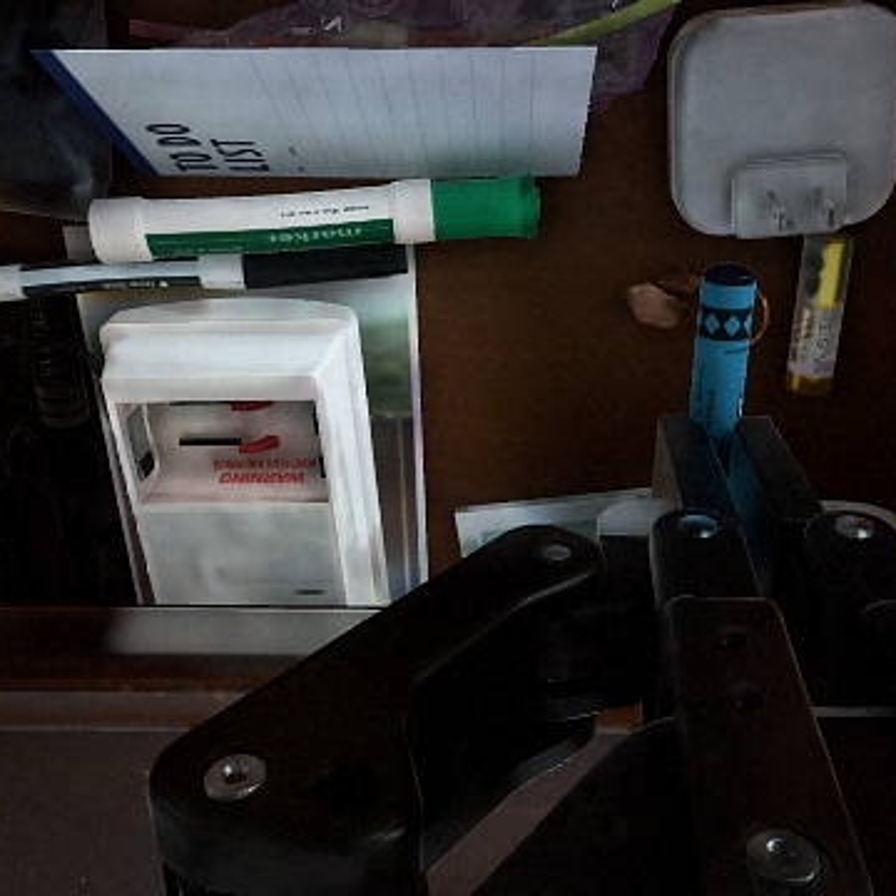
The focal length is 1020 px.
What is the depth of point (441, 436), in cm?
33.7
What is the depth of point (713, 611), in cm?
10.2
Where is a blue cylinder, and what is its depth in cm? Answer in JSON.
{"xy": [725, 297], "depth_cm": 15.4}
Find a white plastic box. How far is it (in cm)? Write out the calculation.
Location: (197, 426)
Edges: (122, 471), (370, 442)
Apparent size = √((370 - 122)² + (471 - 442)²) = 250 px
Actual size ≈ 7.0 cm
Distance = focal length × actual size / apparent size = 1020 × 7.0 / 250 = 28.6 cm
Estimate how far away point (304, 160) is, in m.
0.283
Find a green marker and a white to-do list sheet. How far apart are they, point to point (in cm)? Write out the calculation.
Green marker: at (163, 232), depth ≈ 27.7 cm
White to-do list sheet: at (180, 118), depth ≈ 25.8 cm
Offset in the image plane ≈ 2.7 cm
Depth offset = 27.7 - 25.8 = 1.9 cm
Straight-line distance = √(offset in the image plane² + depth offset²) = √(2.7² + 1.9²) = 3.3 cm
